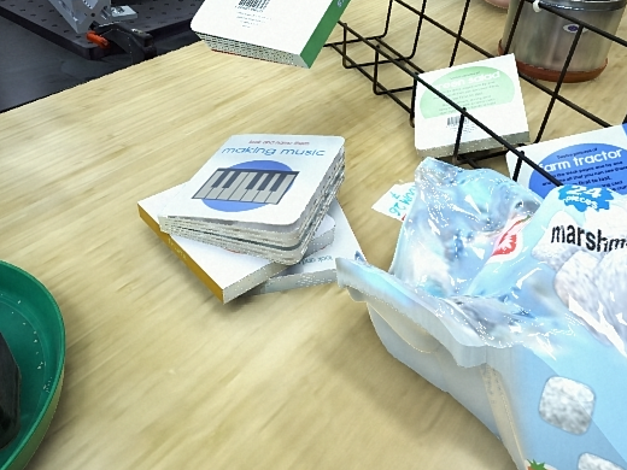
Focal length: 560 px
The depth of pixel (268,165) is 36.0 cm.
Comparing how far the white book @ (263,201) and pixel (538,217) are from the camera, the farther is the white book @ (263,201).
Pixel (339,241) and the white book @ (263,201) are 6.5 cm apart.
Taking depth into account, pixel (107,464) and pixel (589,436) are 20.5 cm apart.
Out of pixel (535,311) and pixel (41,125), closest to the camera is pixel (535,311).
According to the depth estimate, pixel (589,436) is 21.9 cm from the camera.
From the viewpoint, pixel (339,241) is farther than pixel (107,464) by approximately 10.2 cm.
